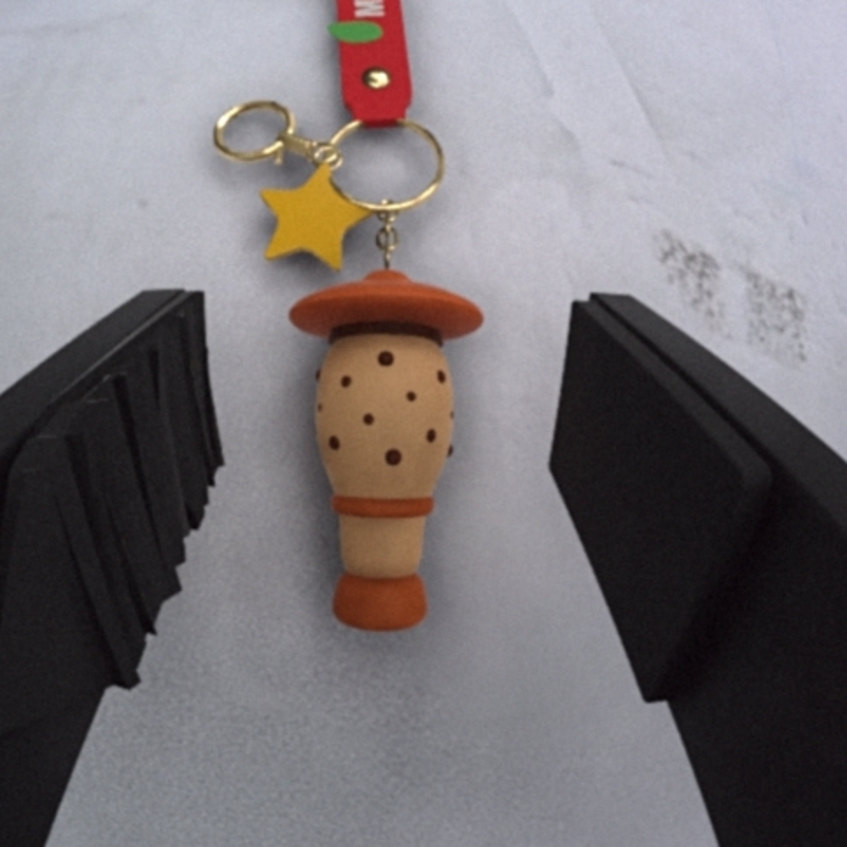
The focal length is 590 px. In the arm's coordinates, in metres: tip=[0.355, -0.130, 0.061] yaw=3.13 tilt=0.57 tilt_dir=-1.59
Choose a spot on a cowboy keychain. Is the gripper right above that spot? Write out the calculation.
Cowboy keychain: at (357, 431)
Where the gripper would land: (385, 401)
Offset right in the picture: about -0.005 m
Offset up in the picture: about -0.005 m
Picture right, in the arm's axes = (cos(yaw), sin(yaw)) = (cos(3.13), sin(3.13)) = (-1.000, 0.012)
Picture up, in the arm's axes = (-sin(yaw), cos(yaw)) = (-0.012, -1.000)
Move = offset right * picture right + offset up * picture up = -0.005 * (-1.000, 0.012) + (-0.005) * (-0.012, -1.000) = (0.005, 0.005) m
Target = tip + move = (0.355, -0.130) + (0.005, 0.005) = (0.360, -0.125) m
Distance to move = sqrt(0.005^2 + 0.005^2) = 0.007 m
Lined up (within 0.02 m)? 0.007 < 0.02, so yes
